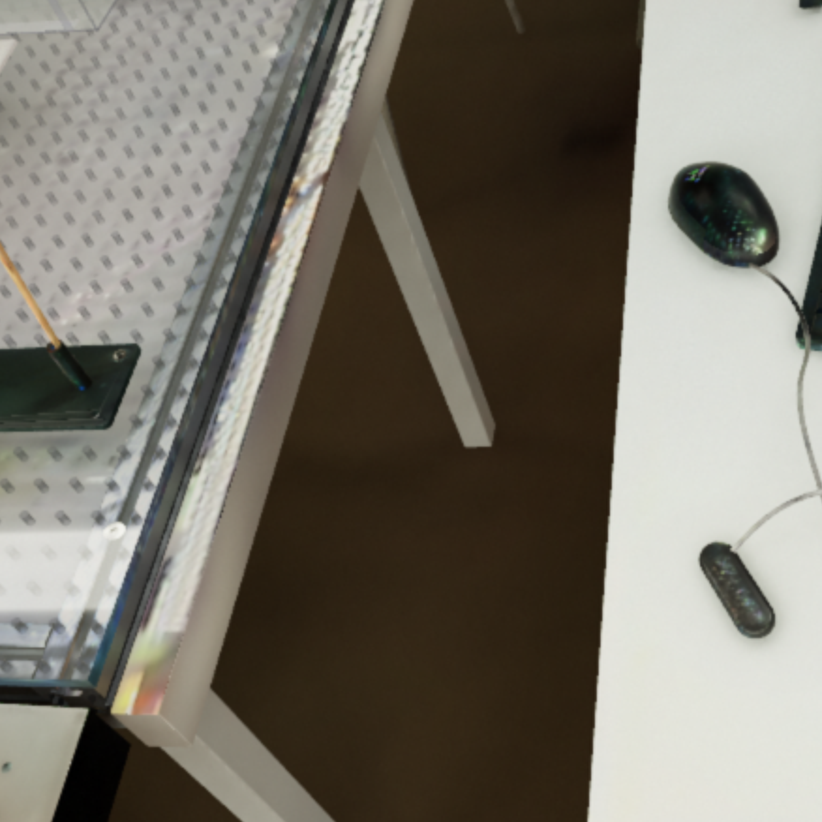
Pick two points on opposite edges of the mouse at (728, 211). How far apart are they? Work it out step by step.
Real size ≈ 6.1 cm
Edges: (694, 243), (758, 185)
Size in pixels = sqrt((758 - 694)^2 + (243 - 185)^2) = 86 px
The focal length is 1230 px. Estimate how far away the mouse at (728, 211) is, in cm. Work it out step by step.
Distance from the camera = focal length * real size / size in pixels = 1230 * 6.1 / 86 = 87.2 cm
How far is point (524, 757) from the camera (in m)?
1.428
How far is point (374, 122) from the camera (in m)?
1.066
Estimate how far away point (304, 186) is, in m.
0.961
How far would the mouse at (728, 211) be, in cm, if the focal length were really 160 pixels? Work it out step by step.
Distance from the camera = focal length * real size / size in pixels = 160 * 6.1 / 86 = 11.3 cm
